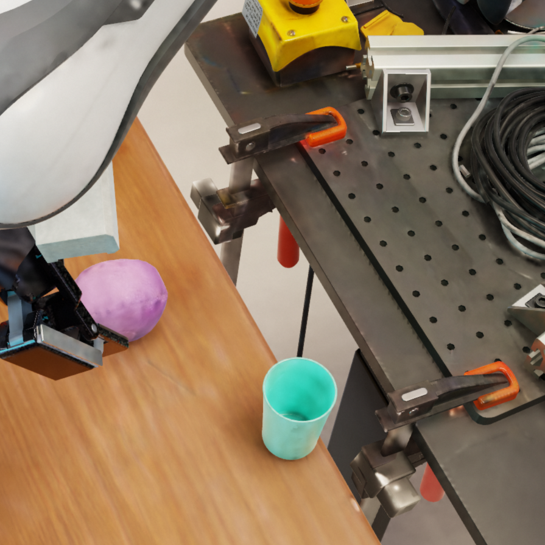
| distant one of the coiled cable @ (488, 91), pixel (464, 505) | The coiled cable @ (488, 91) |
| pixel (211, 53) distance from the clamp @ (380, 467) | 39.7 centimeters |
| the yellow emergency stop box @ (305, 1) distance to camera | 104.9 centimeters |
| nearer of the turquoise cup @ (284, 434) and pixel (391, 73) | The turquoise cup @ (284, 434) |
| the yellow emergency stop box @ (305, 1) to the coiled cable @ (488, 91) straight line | 16.7 centimeters |
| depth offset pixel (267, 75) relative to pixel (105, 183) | 49.5 centimeters |
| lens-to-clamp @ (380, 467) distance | 93.7 centimeters |
